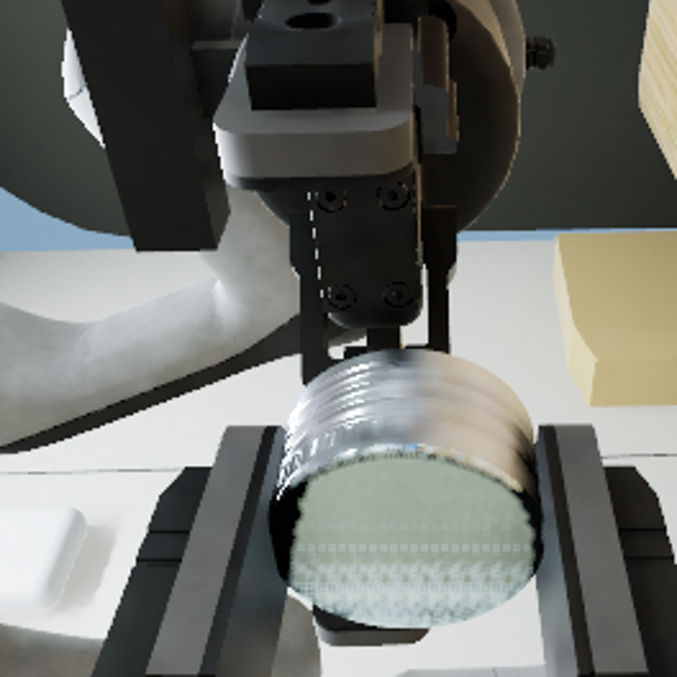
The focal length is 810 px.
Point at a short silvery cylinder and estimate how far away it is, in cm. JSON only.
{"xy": [362, 532], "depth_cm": 9.8}
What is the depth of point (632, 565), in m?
0.09
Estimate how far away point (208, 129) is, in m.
0.24
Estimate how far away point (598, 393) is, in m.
1.64
